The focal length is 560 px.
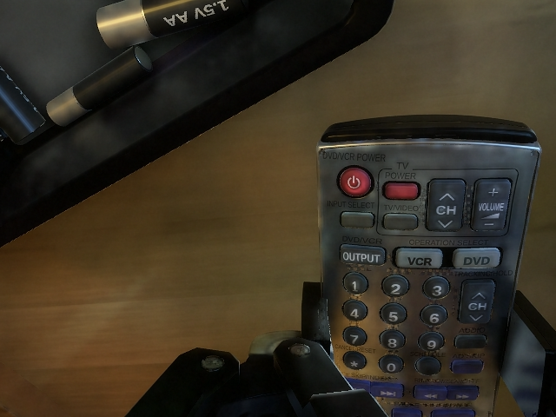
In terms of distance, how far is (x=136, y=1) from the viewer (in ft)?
0.58

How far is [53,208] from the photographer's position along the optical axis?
0.590 ft

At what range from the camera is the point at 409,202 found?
13.3 cm

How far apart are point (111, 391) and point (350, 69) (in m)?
0.21

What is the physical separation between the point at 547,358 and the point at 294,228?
12.4 cm

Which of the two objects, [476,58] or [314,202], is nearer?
[476,58]

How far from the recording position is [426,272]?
142 millimetres

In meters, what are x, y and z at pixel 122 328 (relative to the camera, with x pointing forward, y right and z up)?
(0.276, -0.076, -0.059)

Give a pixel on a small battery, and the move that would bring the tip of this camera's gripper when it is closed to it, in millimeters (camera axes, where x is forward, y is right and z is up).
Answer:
[120, 74], offset (24, -93, 78)

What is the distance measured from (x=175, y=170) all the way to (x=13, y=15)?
0.259 feet

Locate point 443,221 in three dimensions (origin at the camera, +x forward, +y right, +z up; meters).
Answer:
(0.133, 0.039, -0.003)

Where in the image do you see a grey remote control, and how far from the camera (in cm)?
(440,259), 13.8 cm

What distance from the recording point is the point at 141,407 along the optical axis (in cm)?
10.2

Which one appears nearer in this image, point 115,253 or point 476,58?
point 476,58

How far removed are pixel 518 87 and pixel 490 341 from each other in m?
0.09

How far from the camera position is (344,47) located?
5.69 inches

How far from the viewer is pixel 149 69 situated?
0.19 metres

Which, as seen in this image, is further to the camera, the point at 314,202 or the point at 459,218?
the point at 314,202

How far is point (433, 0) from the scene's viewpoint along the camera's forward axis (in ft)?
0.60
